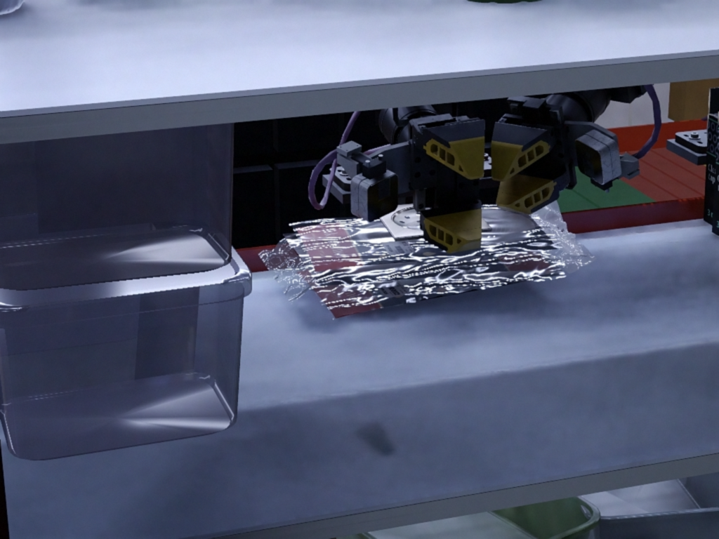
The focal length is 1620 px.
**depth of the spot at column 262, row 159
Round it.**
302 centimetres.

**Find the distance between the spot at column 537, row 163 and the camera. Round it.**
169 centimetres.

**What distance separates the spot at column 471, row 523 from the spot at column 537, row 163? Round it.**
41 centimetres.

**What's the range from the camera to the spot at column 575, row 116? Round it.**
168 centimetres.

